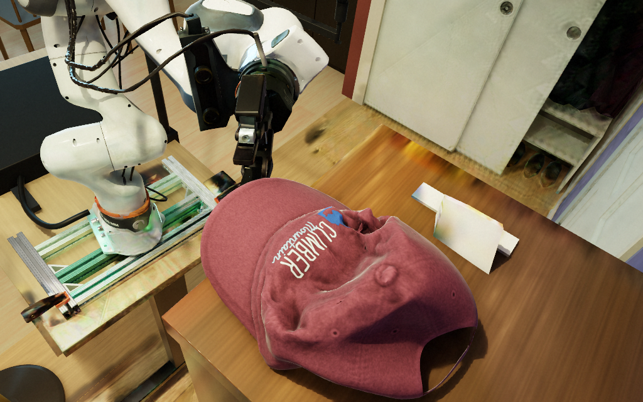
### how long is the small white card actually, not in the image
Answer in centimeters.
Approximately 7.2 cm.

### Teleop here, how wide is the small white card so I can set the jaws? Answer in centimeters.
Approximately 5.1 cm.

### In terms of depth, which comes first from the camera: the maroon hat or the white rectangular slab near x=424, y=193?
That would be the maroon hat.

